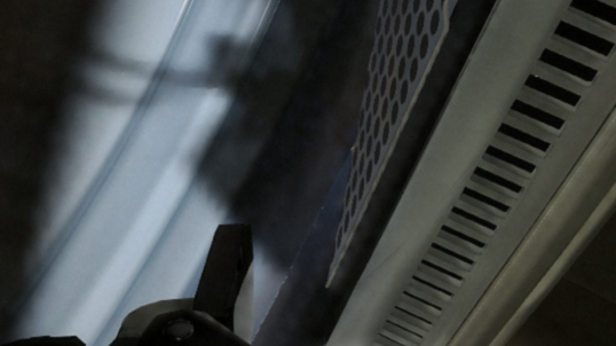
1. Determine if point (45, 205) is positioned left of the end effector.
yes
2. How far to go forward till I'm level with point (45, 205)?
23.8 cm
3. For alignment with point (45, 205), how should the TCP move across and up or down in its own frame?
17.8 cm to the left and 9.4 cm down
